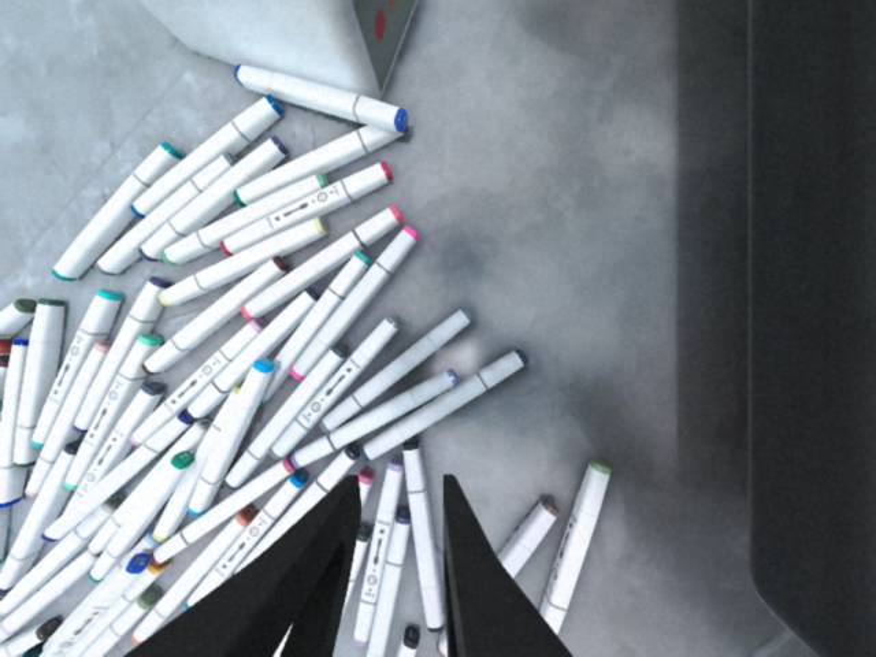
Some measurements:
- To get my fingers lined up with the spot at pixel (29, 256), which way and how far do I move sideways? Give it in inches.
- Left: 14.4 in.
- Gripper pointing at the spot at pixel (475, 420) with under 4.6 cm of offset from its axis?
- No.
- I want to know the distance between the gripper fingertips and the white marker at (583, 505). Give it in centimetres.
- 20.0 cm.
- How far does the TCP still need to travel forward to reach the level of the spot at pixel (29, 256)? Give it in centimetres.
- 20.7 cm.
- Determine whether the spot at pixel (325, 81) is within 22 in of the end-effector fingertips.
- Yes.
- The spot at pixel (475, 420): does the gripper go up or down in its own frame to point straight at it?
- Down.
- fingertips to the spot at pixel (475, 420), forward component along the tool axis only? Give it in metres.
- 0.138 m.
